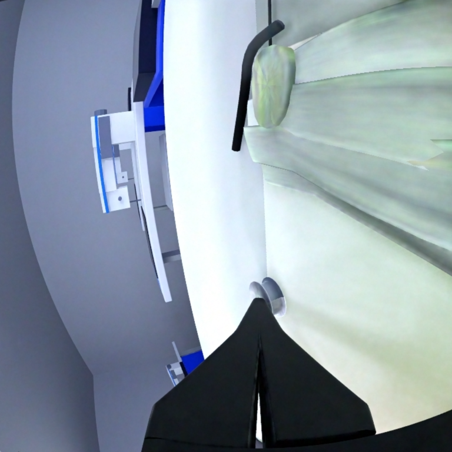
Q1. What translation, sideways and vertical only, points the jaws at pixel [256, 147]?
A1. 0.000 m left, then 0.070 m up.

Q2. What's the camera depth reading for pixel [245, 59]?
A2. Around 0.086 m.

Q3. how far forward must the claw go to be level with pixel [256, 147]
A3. Around 0.007 m.

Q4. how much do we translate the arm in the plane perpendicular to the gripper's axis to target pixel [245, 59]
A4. 0.005 m left, then 0.106 m up.

